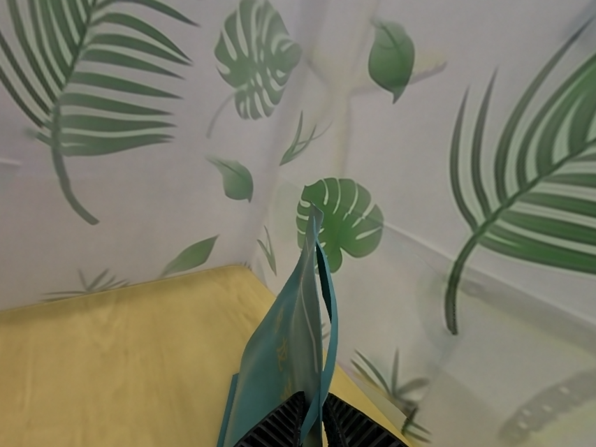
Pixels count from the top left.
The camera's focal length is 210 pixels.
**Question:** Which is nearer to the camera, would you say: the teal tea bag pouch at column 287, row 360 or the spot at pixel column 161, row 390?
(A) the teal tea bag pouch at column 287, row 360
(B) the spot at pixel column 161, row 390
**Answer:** A

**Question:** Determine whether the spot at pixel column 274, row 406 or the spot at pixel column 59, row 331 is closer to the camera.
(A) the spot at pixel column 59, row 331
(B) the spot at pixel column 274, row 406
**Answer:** B

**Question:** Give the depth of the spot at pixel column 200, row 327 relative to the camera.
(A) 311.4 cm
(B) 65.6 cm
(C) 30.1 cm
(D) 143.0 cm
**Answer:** C

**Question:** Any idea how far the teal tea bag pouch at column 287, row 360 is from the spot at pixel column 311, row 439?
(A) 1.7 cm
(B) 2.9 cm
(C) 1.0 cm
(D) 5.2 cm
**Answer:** D

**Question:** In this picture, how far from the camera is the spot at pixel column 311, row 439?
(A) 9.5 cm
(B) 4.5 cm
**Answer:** A

